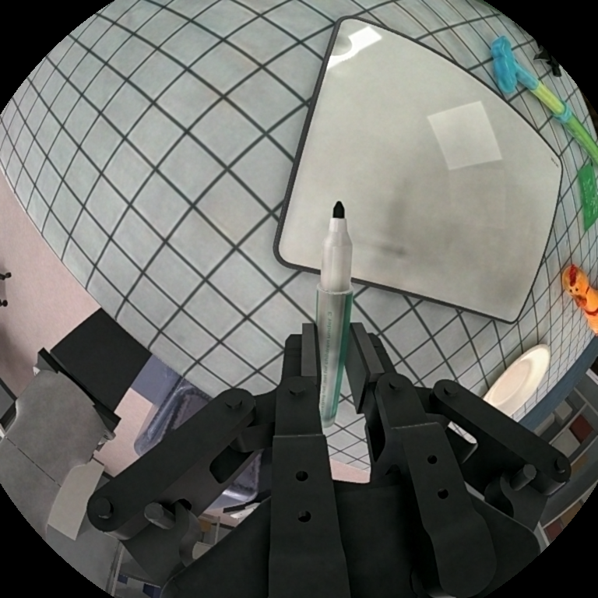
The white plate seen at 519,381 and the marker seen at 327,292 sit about 16.8 in from each other.
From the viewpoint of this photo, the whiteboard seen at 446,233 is 6.7 in away.
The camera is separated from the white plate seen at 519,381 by 10.7 in.
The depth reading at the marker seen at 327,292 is 3.7 in.
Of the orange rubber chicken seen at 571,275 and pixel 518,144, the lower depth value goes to pixel 518,144.
